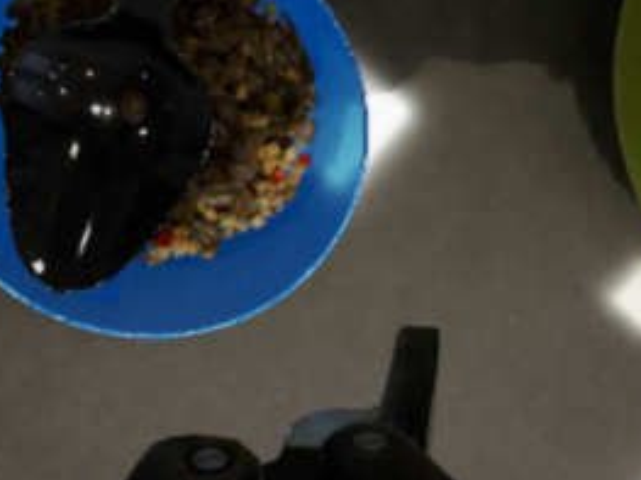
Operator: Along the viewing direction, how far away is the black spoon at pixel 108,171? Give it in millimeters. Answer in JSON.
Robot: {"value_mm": 288}
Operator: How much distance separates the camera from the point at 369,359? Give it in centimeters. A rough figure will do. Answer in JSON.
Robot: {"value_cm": 35}
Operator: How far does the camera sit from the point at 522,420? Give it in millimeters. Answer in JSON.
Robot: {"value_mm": 367}
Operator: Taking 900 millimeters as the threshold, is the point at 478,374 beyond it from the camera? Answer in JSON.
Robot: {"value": false}
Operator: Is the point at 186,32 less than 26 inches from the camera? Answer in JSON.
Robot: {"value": true}
